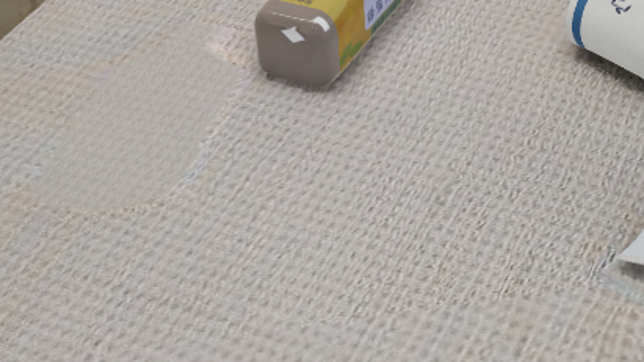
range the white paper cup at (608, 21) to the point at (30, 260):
43 cm
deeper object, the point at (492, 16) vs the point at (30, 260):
the point at (492, 16)
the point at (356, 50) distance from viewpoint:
101 cm
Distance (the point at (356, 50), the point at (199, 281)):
26 cm
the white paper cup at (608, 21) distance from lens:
96 cm
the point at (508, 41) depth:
103 cm
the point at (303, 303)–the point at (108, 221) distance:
15 cm
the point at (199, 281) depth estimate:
84 cm
